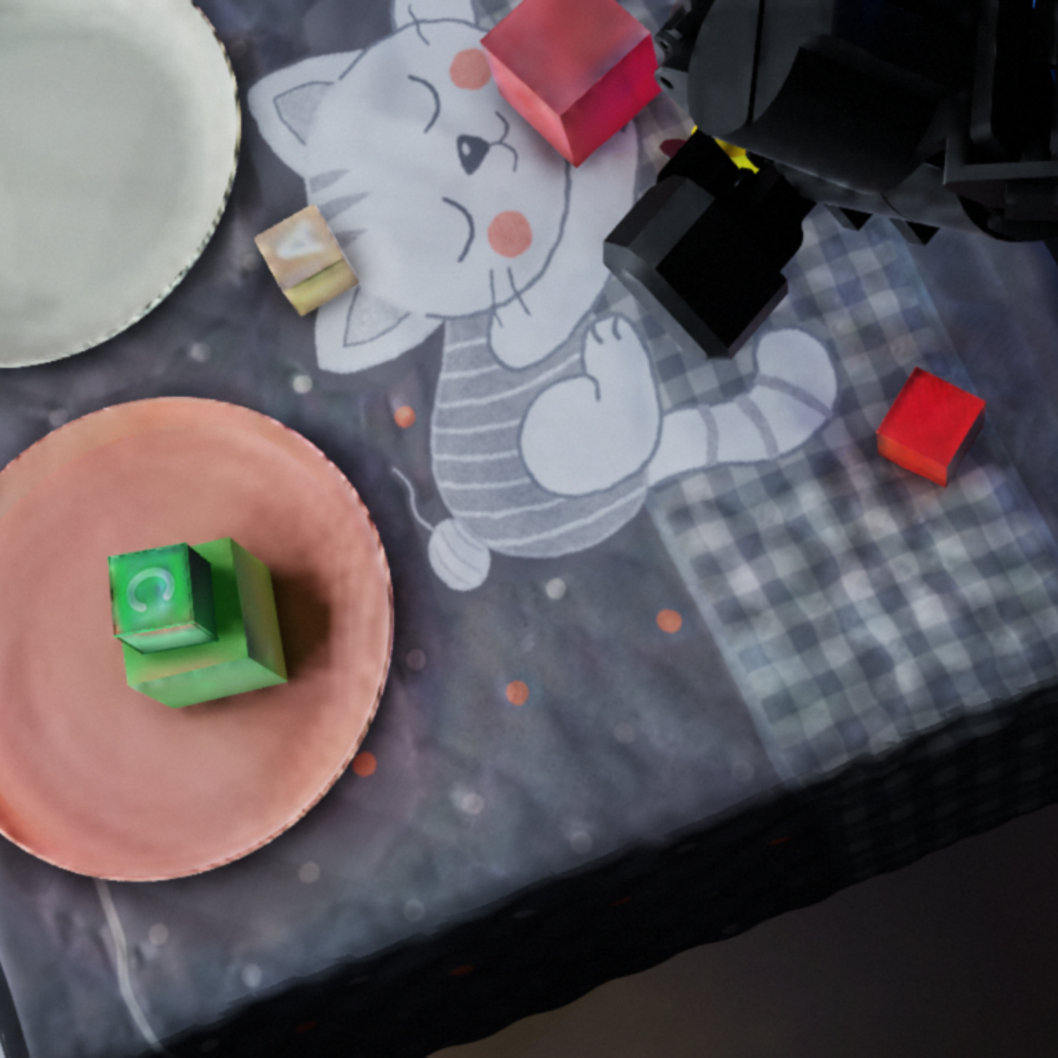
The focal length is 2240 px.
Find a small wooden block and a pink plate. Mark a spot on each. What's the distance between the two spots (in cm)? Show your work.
Small wooden block: at (317, 273), depth ≈ 91.8 cm
Pink plate: at (25, 613), depth ≈ 93.1 cm
Difference across the image ≈ 18.6 cm
Depth difference = 93.1 - 91.8 = 1.3 cm
Total distance = √(difference across the image² + depth difference²) = √(18.6² + 1.3²) = 18.6 cm
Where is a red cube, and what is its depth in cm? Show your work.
Pixel: (582, 105)
Opposite edges: (519, 4), (629, 120)
Span in pixels = √((629 - 519)² + (120 - 4)²) = 160 px
Real span ≈ 6.9 cm
Depth = focal length · real span / span in pixels = 2240 · 6.9 / 160 = 96.6 cm
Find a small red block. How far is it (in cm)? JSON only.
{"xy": [925, 407], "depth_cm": 84.9}
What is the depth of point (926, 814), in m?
0.935
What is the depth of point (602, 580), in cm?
88.6
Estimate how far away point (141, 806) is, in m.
0.898
